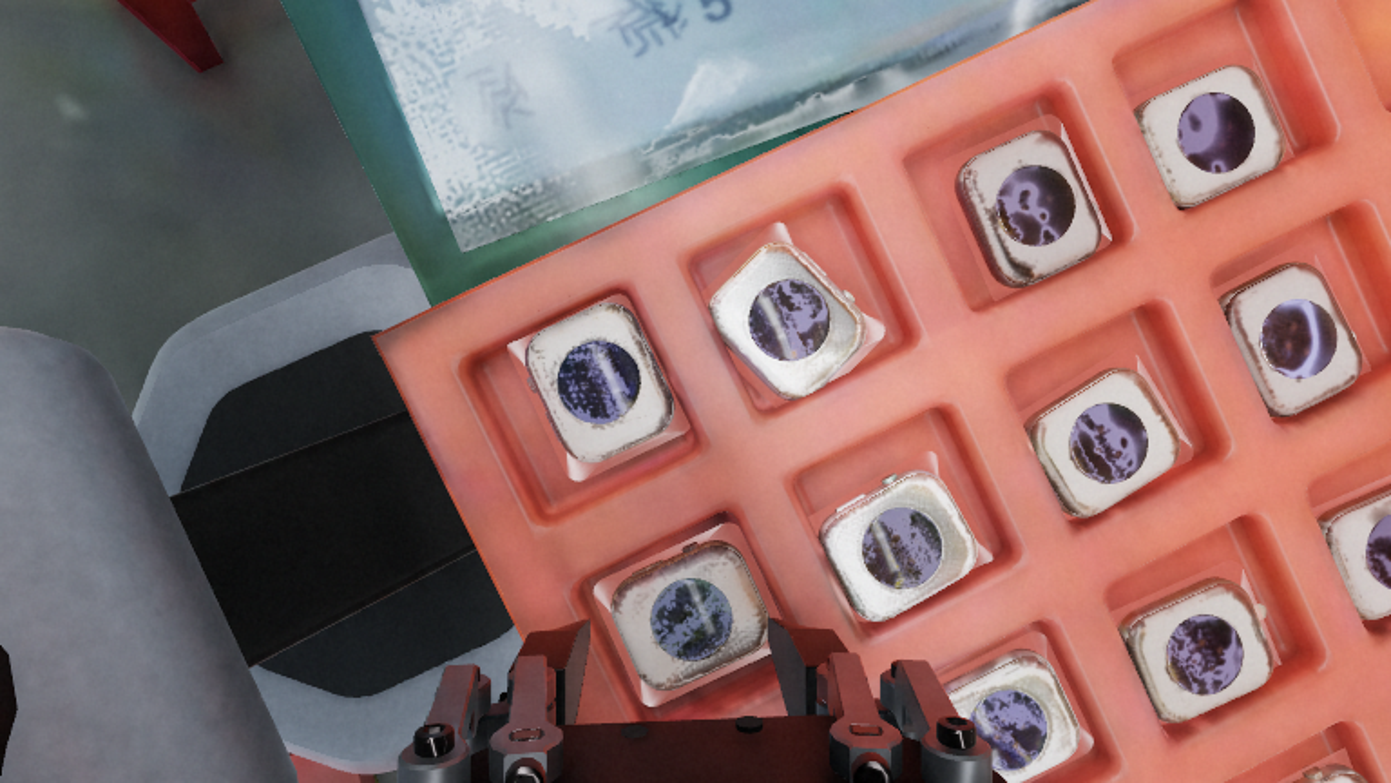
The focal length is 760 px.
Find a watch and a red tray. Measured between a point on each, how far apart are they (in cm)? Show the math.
Watch: at (576, 372), depth ≈ 23.6 cm
Red tray: at (906, 231), depth ≈ 23.8 cm
Difference in the image plane ≈ 11.2 cm
Depth difference = 23.8 - 23.6 = 0.2 cm
Distance = √(difference in the image plane² + depth difference²) = √(11.2² + 0.2²) = 11.2 cm
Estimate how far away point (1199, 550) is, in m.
0.256
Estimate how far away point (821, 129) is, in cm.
23.7
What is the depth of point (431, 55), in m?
0.257
